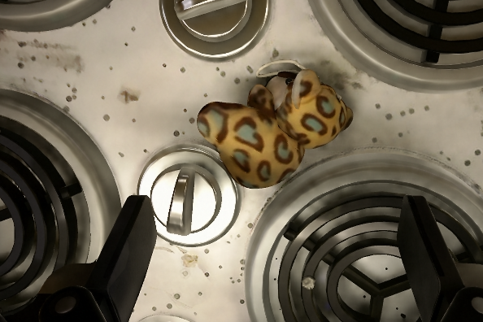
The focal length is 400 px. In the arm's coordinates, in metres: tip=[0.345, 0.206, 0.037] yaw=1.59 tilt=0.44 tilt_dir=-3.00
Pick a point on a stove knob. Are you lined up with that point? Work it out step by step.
Stove knob: pixel (201, 13)
Where the gripper would land: (280, 179)
Gap right in the image ≈ -0.037 m
Gap up in the image ≈ 0.072 m
Image right, in the arm's axes = (cos(yaw), sin(yaw)) = (cos(1.59), sin(1.59)) = (-0.019, 1.000)
Image up, in the arm's axes = (-sin(yaw), cos(yaw)) = (-1.000, -0.019)
Move = gap right × image right + gap up × image up = -0.037 × (-0.019, 1.000) + 0.072 × (-1.000, -0.019) = (-0.071, -0.038) m
Goal = tip + move = (0.345, 0.206) + (-0.071, -0.038) = (0.274, 0.168) m
Length of the move = √((-0.071)² + (-0.038)²) = 0.081 m
Lined up (within 0.02 m)? 0.081 ≥ 0.02, so no
